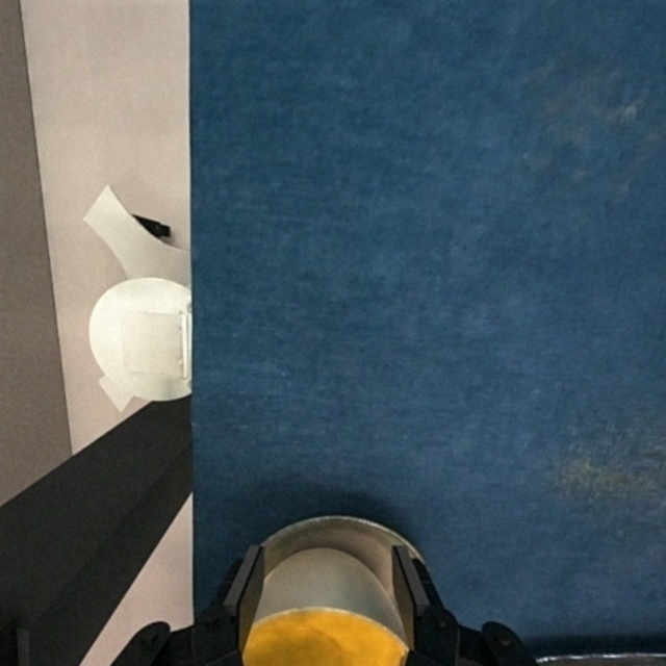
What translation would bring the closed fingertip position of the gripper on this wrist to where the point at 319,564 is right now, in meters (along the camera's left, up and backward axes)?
(0.006, -0.034, -0.040)

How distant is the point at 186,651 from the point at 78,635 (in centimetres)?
38.6

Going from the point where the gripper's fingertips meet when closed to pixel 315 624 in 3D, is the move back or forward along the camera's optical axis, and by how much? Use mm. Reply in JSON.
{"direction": "forward", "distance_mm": 24}

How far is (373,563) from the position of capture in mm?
217

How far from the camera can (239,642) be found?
105 millimetres

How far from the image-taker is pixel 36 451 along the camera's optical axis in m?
1.007

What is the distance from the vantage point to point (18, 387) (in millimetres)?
955

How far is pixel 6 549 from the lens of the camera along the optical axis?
0.291 metres

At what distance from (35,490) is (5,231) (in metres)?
0.942

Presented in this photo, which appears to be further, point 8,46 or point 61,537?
point 8,46

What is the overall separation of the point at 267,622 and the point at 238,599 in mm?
85

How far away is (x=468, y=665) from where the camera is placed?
0.090m

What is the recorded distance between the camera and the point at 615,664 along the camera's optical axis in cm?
21.6

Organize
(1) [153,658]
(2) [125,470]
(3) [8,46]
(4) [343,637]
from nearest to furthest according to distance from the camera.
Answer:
(1) [153,658] → (4) [343,637] → (2) [125,470] → (3) [8,46]

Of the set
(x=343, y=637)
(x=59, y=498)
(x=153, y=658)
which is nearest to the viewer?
(x=153, y=658)

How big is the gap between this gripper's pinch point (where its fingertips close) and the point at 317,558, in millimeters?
59

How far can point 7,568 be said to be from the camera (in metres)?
0.276

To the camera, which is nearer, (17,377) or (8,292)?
(8,292)

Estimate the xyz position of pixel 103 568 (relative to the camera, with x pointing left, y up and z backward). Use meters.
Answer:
(0.270, -0.278, -0.325)

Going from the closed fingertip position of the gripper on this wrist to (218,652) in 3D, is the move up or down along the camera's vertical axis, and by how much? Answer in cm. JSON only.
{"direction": "up", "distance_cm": 1.7}

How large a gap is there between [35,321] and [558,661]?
4.510 feet

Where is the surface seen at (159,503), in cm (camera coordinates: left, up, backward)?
(27.3, -26.8, -43.4)

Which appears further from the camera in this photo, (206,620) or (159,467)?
(159,467)

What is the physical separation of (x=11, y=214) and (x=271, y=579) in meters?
1.253

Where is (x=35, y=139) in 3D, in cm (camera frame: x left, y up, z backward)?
(85.9, 55.8, -79.8)

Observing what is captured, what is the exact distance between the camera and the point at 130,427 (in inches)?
20.14

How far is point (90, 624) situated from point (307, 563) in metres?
0.351
